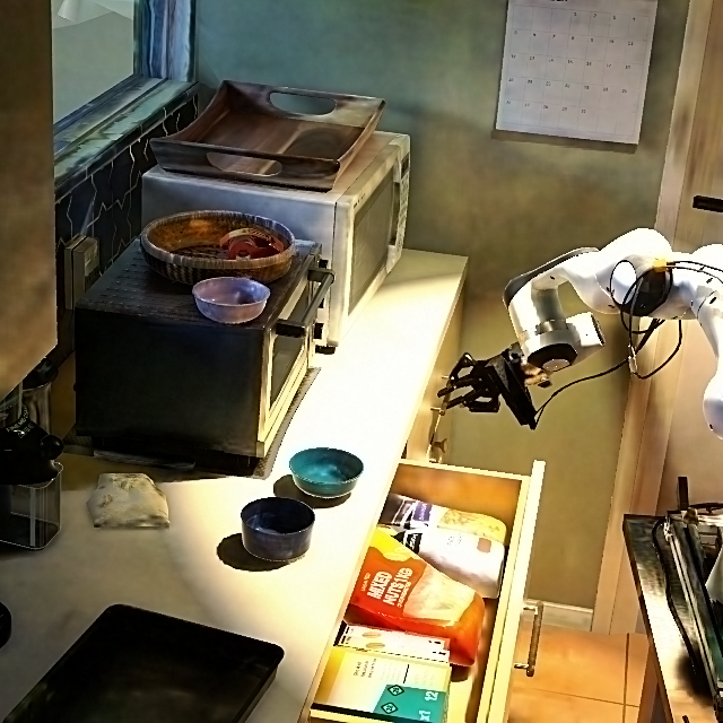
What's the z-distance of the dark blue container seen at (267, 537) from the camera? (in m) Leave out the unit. 2.07
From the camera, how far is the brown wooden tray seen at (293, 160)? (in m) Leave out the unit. 2.65
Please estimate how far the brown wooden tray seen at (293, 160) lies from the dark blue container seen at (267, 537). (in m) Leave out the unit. 0.84
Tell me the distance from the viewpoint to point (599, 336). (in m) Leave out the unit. 2.77
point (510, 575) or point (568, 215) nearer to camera point (510, 575)
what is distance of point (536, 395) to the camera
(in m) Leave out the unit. 3.42
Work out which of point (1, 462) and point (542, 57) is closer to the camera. point (1, 462)
